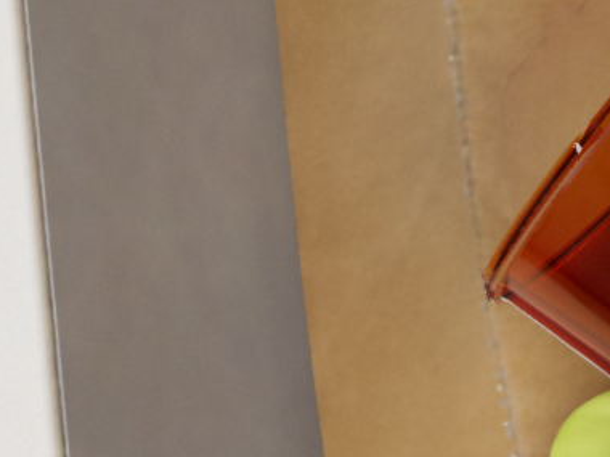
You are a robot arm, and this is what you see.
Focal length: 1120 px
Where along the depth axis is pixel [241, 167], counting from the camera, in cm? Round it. About 20 centimeters.
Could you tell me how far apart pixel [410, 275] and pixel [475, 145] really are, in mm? Best guess: 26 millimeters.
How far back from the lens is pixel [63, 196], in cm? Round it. Maybe 16 centimeters.
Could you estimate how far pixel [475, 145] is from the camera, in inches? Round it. I'd estimate 8 inches.
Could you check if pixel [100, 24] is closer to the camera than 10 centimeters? No
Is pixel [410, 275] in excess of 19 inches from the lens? No
